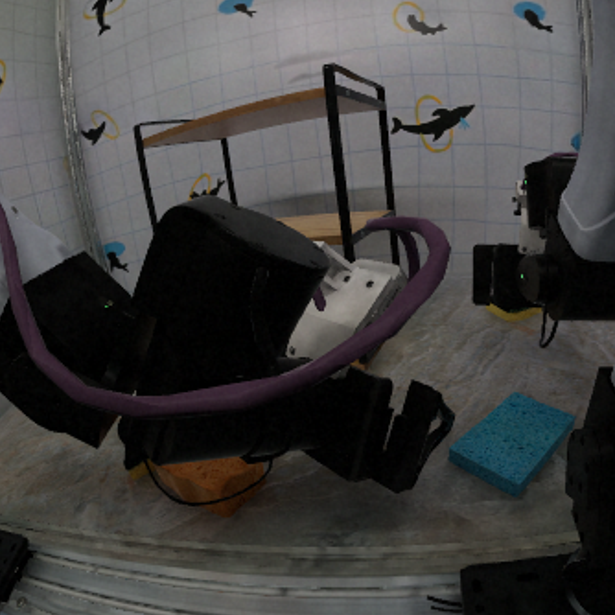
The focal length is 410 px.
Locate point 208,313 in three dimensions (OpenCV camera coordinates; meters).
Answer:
(-0.038, 0.001, 0.159)

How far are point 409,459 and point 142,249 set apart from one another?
3.196 ft

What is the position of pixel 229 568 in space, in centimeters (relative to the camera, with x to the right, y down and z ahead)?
(-7.3, 20.4, 28.7)

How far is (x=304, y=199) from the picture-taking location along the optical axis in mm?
916

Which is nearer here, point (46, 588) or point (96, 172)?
point (46, 588)

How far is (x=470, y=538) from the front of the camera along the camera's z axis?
0.838 feet

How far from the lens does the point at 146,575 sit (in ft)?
0.931

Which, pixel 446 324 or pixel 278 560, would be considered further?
pixel 446 324

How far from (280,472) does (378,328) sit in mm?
317

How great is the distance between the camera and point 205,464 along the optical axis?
1.158ft

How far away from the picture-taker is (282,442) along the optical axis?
0.216 m

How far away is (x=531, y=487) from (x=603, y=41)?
331 millimetres

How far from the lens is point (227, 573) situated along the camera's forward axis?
0.272 metres

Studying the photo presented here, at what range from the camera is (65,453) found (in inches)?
18.68

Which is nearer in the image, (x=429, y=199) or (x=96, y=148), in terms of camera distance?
(x=429, y=199)

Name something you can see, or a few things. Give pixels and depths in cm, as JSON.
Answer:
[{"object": "blue cleaning sponge", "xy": [531, 429], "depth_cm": 33.3}]

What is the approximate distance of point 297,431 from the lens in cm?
21.8

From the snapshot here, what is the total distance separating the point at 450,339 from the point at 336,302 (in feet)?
1.207
